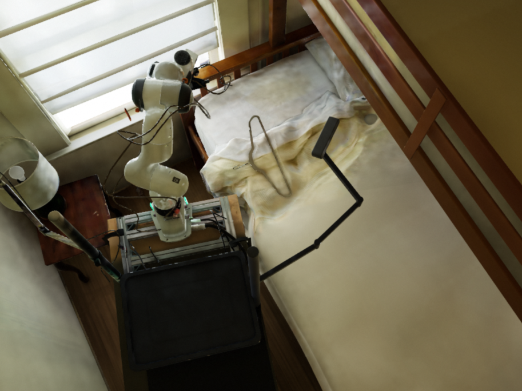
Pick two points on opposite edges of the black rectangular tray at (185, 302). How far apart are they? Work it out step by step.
Physical size: about 38.9 cm
Endpoints: (177, 262), (196, 358)
Size in pixels = sqrt((196 - 177)^2 + (358 - 262)^2) = 98 px
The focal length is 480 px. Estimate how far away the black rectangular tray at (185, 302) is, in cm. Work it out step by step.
Depth = focal length * physical size / size in pixels = 480 * 38.9 / 98 = 190.5 cm
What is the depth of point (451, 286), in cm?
217.8
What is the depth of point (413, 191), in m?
2.335
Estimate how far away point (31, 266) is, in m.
2.504
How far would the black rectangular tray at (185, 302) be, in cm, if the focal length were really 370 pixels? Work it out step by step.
Depth = focal length * physical size / size in pixels = 370 * 38.9 / 98 = 146.9 cm
